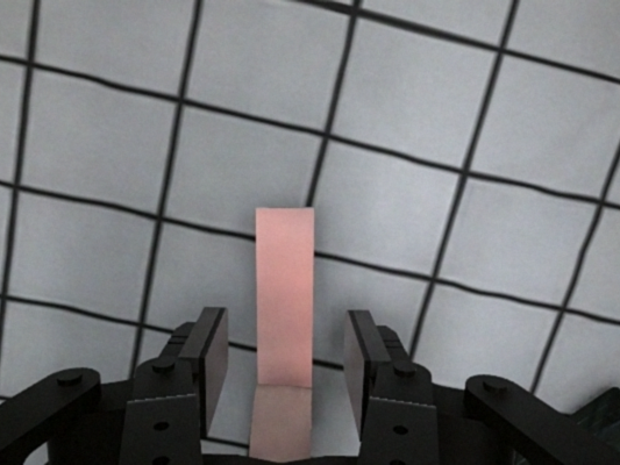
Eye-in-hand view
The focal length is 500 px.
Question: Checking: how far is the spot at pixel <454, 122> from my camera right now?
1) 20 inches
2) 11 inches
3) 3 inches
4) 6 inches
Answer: 4)

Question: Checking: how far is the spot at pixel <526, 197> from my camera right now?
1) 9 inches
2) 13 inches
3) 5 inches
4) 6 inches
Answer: 4)

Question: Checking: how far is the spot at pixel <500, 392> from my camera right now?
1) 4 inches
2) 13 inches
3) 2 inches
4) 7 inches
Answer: 1)

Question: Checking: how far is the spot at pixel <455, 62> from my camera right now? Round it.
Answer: 6 inches

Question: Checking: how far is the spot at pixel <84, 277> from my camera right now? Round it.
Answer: 6 inches

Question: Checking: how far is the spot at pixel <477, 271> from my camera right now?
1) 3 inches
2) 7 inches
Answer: 2)

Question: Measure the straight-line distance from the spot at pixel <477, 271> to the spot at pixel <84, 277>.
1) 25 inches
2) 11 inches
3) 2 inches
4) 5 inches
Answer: 4)

